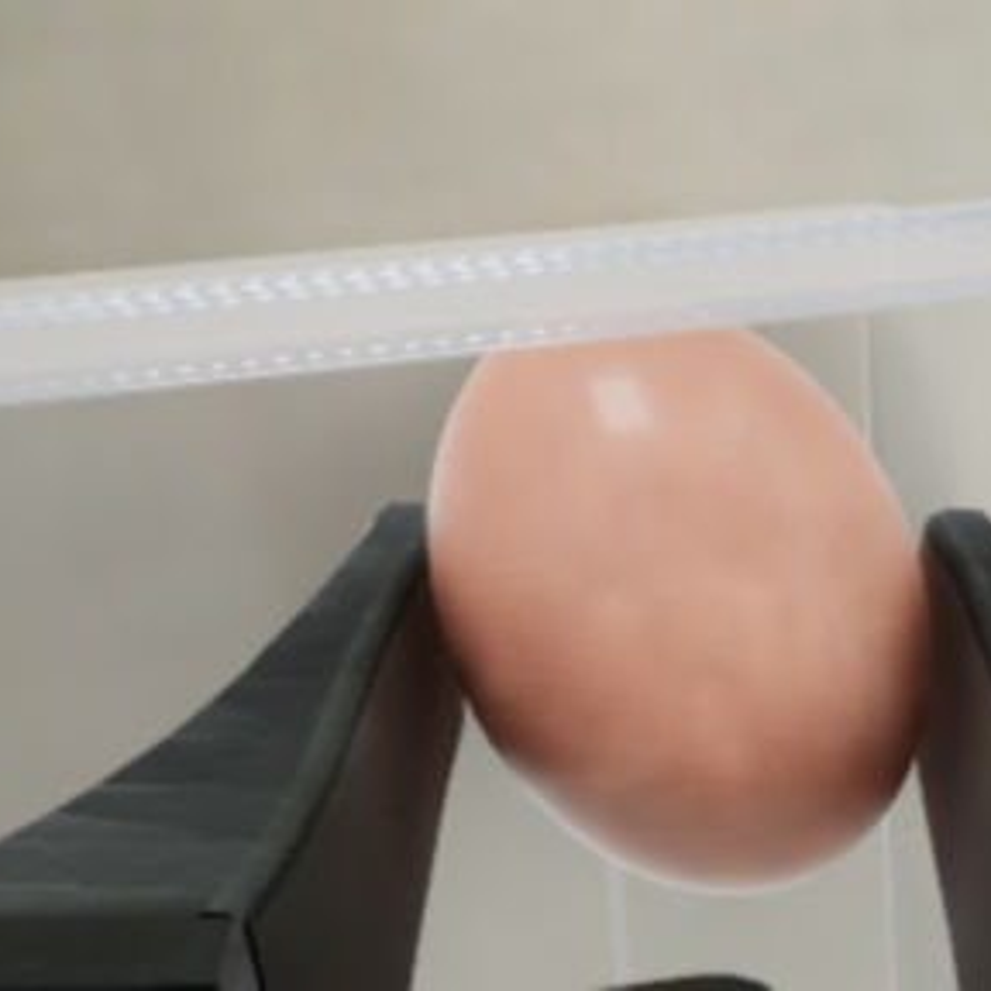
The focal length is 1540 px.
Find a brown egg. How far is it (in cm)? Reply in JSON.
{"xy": [645, 504], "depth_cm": 11.8}
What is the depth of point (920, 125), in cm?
16.4
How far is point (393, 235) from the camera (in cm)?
15.8
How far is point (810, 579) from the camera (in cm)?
12.1
